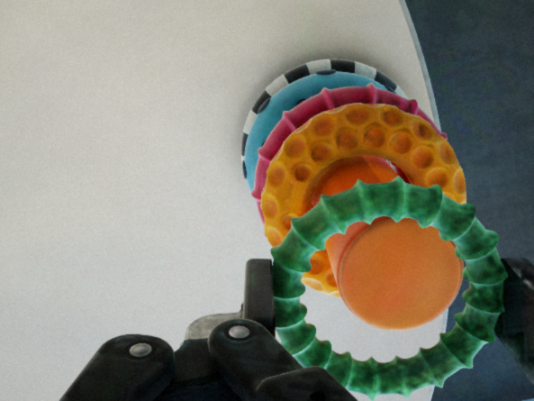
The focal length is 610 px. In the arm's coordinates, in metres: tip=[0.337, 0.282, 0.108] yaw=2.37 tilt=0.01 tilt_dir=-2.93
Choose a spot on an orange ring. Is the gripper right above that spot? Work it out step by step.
Orange ring: at (330, 127)
Spot straight below the gripper: (365, 253)
Error right in the image ≈ -0.002 m
Error up in the image ≈ 0.027 m
Image right, in the arm's axes = (cos(yaw), sin(yaw)) = (cos(2.37), sin(2.37)) = (-0.717, 0.697)
Image up, in the arm's axes = (-sin(yaw), cos(yaw)) = (-0.697, -0.717)
Move = error right × image right + error up × image up = -0.002 × (-0.717, 0.697) + 0.027 × (-0.697, -0.717) = (-0.017, -0.021) m
New position = tip + move = (0.337, 0.282) + (-0.017, -0.021) = (0.320, 0.261) m
Distance to move = √((-0.017)² + (-0.021)²) = 0.027 m
Lined up (within 0.02 m)? 0.027 ≥ 0.02, so no
